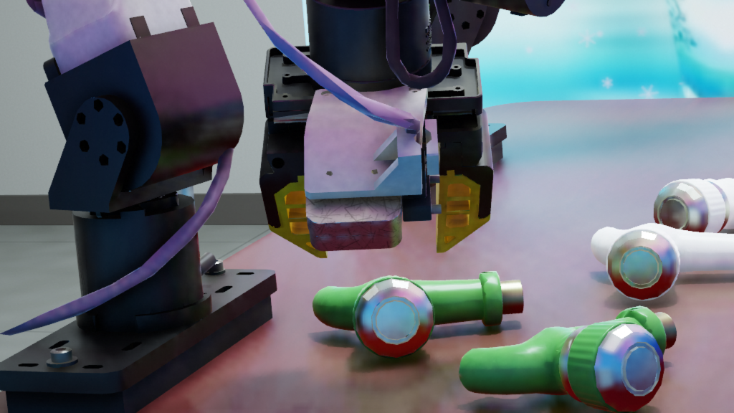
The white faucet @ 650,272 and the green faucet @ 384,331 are 161 millimeters apart.
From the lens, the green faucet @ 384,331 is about 974 millimeters away.
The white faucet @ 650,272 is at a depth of 1046 millimeters.
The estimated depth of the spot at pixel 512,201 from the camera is 1350 millimeters.
